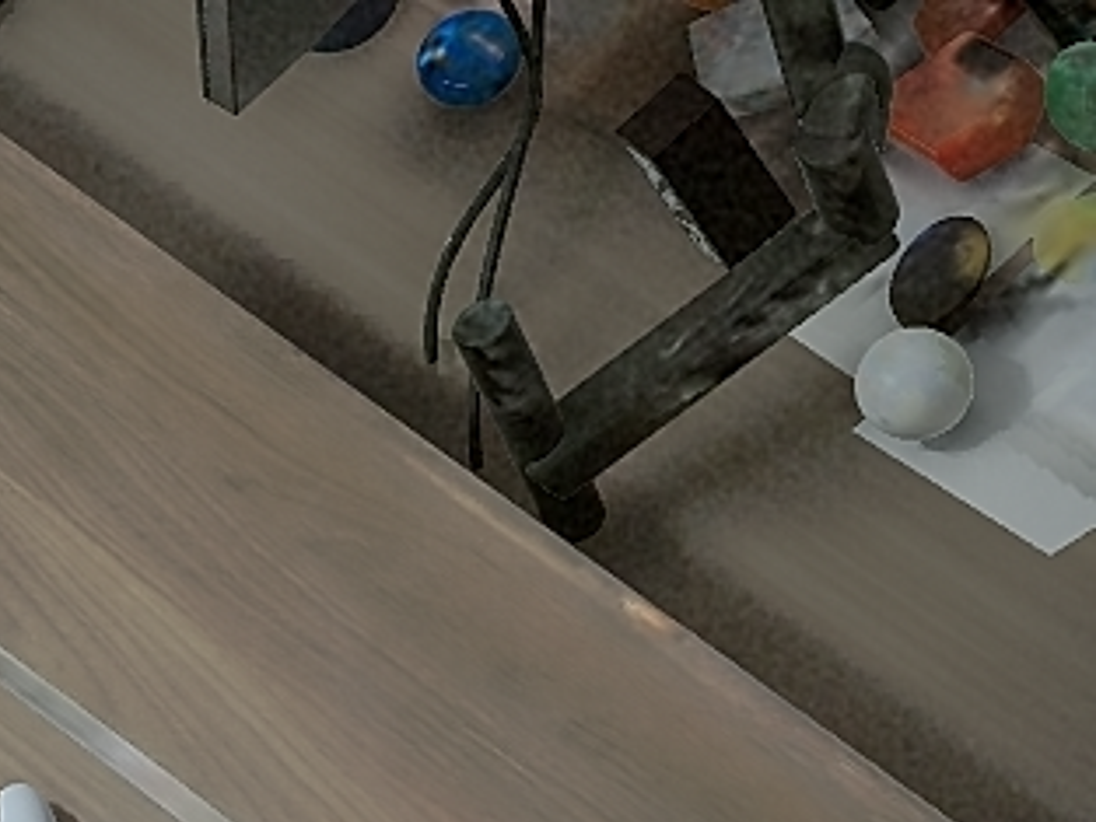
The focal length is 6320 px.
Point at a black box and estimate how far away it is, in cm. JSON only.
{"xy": [740, 194], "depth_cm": 386.8}
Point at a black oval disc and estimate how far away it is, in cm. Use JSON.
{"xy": [919, 285], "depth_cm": 382.9}
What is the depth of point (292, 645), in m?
3.653
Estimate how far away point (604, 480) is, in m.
3.854
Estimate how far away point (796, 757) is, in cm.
347.7
